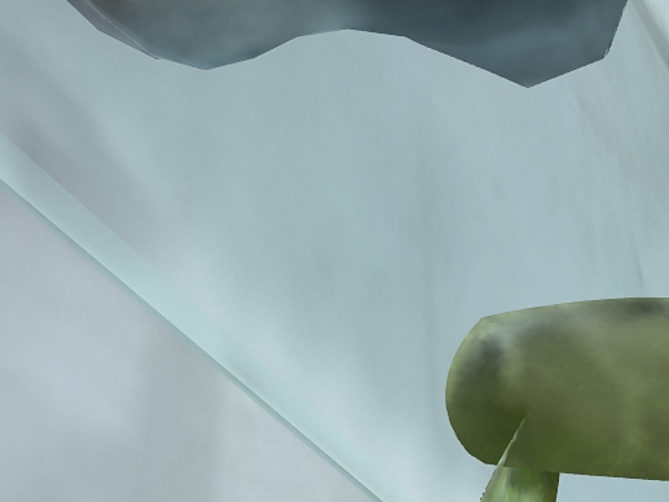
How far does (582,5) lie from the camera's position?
5.41 inches

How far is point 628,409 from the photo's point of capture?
20.1cm

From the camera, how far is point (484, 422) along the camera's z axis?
0.655 feet

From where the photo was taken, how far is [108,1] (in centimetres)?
13.4

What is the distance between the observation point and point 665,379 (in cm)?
19.6

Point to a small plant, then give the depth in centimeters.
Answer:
(510, 397), 19.9 centimeters

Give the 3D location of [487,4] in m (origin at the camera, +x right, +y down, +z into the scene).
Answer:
(0.014, -0.023, 0.136)

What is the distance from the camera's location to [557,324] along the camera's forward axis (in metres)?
0.191

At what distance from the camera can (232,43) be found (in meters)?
0.139

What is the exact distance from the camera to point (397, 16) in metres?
0.137
